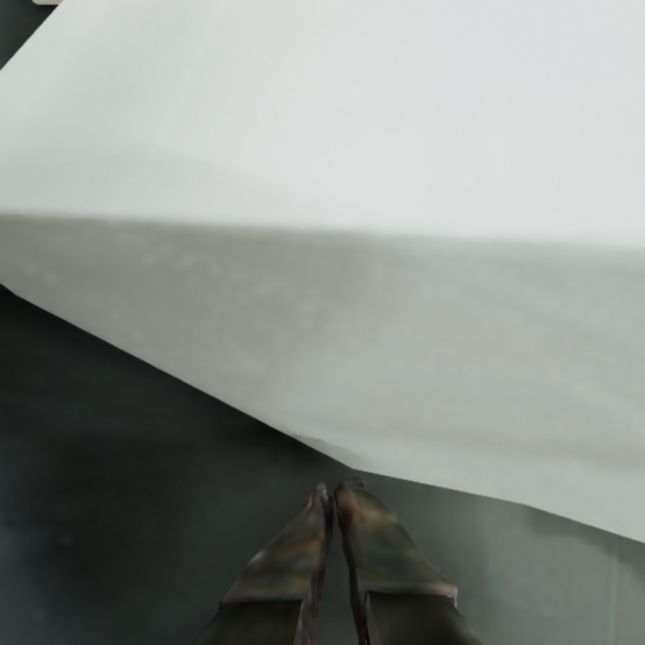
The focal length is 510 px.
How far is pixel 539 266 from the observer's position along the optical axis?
2.6cm

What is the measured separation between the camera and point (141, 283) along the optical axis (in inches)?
2.39

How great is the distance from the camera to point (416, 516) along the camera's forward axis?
0.145 m

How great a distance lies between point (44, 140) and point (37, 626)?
0.323 ft

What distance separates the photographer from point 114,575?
11.4 cm

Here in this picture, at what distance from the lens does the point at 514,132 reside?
29 mm

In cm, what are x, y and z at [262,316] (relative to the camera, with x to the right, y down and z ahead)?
(-0.6, -0.1, 5.2)

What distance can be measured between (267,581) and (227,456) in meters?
0.057

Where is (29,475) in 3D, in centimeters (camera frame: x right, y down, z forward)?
(-6.2, 3.3, 11.0)

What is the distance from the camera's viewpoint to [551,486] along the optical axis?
6.3 cm

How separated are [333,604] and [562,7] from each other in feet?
0.454

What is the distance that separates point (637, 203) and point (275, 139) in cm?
2.7

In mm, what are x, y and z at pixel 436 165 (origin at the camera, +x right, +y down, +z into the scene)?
(7, -10, 31)

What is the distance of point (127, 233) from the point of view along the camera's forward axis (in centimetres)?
4.8

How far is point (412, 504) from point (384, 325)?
0.119m

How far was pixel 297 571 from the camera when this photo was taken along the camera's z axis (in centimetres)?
7.5

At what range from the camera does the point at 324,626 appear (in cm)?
13.0

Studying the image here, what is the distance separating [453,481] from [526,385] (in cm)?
5.5
